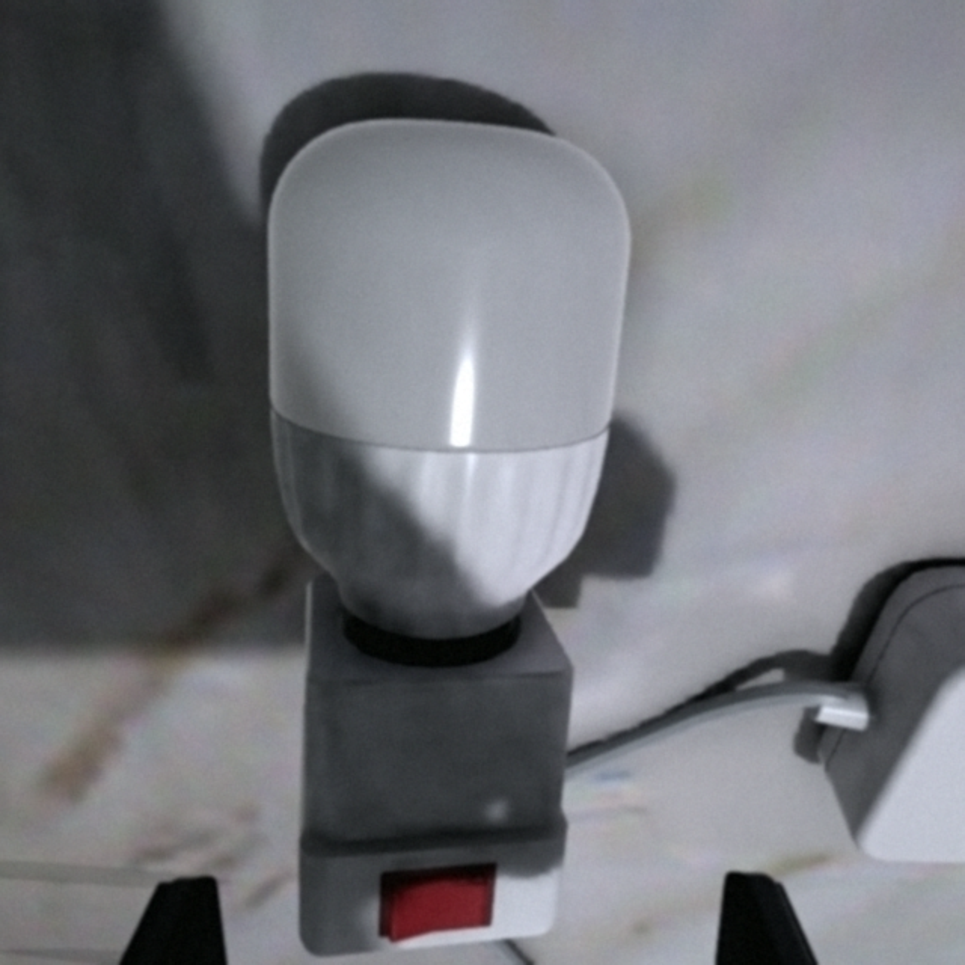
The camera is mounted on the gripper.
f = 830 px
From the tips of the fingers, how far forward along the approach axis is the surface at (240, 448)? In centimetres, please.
Around 5.7 centimetres forward.
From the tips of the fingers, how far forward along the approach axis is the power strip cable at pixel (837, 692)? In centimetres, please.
Around 6.3 centimetres forward.
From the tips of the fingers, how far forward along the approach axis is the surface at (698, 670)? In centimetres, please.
Around 7.8 centimetres forward.
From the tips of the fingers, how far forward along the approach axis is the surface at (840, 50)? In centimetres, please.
Around 3.7 centimetres forward.
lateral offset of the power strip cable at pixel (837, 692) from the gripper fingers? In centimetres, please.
8.3 centimetres to the right or so.
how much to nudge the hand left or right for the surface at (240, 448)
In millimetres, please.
Should be 47 millimetres to the left.
